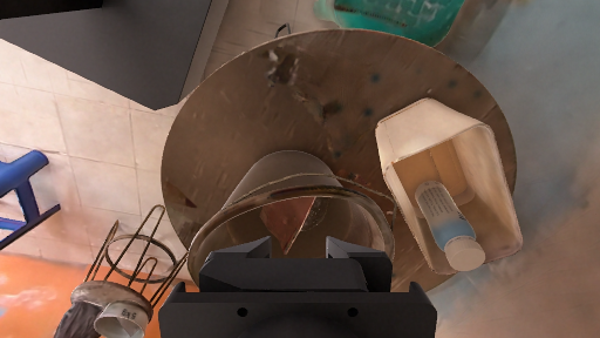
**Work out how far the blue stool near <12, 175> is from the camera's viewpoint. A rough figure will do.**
Close to 49 inches.

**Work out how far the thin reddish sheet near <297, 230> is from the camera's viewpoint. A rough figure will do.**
Close to 17 inches.

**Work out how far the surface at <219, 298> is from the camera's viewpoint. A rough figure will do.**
Close to 4 inches.

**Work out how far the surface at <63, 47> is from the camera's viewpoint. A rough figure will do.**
Close to 34 inches.

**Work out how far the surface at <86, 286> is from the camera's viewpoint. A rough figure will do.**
Close to 46 inches.

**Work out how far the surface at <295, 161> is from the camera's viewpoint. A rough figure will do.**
Close to 16 inches.

